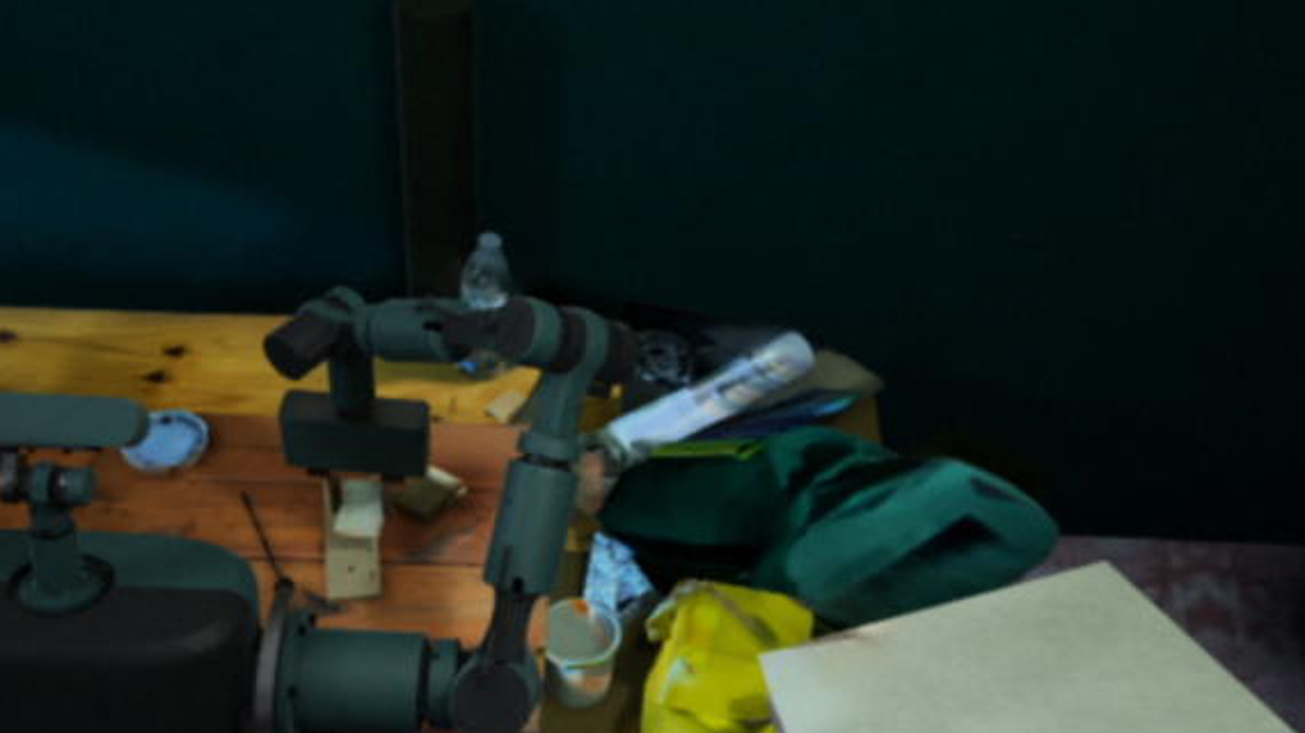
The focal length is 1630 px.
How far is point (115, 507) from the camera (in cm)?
186.7
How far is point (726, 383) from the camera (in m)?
2.125
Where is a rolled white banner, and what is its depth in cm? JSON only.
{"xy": [761, 372], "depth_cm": 215.3}
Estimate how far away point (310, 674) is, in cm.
146.9
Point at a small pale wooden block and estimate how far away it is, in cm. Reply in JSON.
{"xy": [365, 511], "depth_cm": 181.5}
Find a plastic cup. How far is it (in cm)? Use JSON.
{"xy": [571, 686], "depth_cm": 184.5}
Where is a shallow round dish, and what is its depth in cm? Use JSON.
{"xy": [163, 452], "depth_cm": 193.5}
